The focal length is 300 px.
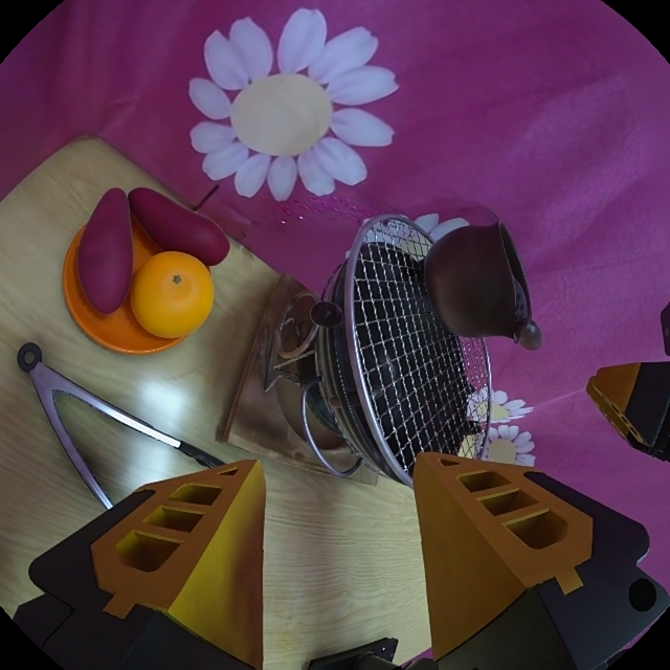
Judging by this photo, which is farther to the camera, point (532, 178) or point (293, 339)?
point (293, 339)

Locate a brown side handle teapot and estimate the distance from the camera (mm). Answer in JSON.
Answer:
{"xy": [476, 263], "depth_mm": 215}

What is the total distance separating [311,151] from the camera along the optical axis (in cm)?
22.3

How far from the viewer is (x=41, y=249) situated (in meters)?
0.166

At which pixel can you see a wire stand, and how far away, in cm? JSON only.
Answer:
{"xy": [304, 389], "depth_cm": 18.7}

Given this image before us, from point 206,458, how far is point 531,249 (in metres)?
0.382

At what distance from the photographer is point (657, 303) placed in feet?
0.740

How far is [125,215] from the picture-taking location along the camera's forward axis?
197 millimetres

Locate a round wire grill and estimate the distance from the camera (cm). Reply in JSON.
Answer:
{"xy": [349, 282], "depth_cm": 17.7}

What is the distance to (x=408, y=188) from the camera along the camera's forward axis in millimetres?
239

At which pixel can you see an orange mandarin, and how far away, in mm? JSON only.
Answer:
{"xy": [175, 283], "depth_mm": 209}

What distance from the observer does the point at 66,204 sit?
0.186m

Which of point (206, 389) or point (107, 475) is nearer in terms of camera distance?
point (107, 475)

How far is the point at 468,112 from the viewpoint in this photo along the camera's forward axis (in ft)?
0.504

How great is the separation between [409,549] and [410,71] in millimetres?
637

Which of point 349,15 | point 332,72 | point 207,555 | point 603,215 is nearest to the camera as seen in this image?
point 207,555

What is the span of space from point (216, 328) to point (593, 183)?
0.391 metres

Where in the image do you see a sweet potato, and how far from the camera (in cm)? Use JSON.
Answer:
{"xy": [106, 286], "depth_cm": 17.9}

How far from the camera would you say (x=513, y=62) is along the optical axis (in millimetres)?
106

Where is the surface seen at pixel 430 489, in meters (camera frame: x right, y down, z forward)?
(0.025, 0.040, 0.068)

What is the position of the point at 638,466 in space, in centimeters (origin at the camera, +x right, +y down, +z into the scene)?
(66.3, 28.8, 35.6)

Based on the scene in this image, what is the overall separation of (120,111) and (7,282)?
0.647 ft
